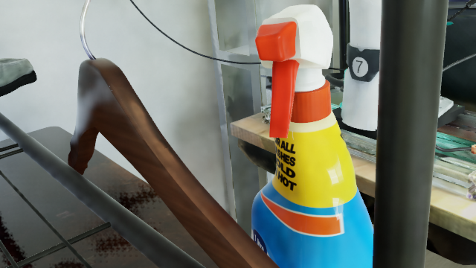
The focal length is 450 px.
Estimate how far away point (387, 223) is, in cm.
11.9
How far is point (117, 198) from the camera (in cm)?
61.7
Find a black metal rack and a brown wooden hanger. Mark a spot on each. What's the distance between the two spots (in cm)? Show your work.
Black metal rack: at (416, 94), depth ≈ 10.3 cm
Brown wooden hanger: at (185, 196), depth ≈ 23.7 cm
Gap across the image ≈ 8.0 cm
Depth gap = 23.7 − 10.3 = 13.4 cm
Distance = √(gap across the image² + depth gap²) = √(8.0² + 13.4²) = 15.6 cm
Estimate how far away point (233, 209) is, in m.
1.551
